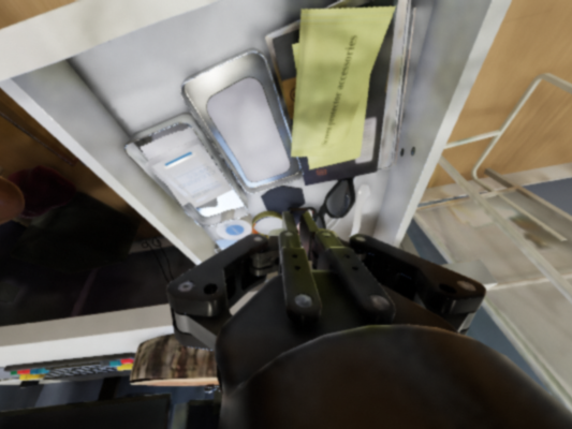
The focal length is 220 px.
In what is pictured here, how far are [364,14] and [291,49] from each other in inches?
2.13

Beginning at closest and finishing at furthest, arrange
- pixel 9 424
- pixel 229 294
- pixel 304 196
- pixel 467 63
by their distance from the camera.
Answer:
pixel 229 294 → pixel 467 63 → pixel 304 196 → pixel 9 424

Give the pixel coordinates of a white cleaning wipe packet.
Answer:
(184,139)

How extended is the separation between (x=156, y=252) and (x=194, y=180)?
1316 mm

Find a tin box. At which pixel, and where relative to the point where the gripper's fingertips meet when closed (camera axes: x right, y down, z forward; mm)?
[132, 147], offset (-173, -80, 46)

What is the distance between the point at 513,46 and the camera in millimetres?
787

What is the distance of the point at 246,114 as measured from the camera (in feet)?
0.719

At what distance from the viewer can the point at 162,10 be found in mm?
105

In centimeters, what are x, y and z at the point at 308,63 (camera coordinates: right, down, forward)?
(1.6, -12.0, 17.6)

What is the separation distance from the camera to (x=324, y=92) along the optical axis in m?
0.196

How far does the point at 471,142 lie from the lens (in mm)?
1092

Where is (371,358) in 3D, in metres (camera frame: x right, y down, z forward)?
(0.014, 0.024, 0.038)

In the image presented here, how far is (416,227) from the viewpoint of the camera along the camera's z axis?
3.963 ft

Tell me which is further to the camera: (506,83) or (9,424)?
(506,83)

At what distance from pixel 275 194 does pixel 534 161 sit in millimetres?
1625

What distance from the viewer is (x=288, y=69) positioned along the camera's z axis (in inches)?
7.36

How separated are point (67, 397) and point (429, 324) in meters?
1.558

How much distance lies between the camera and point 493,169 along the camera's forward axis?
1.233m

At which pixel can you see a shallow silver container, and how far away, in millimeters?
(236, 107), 213 millimeters
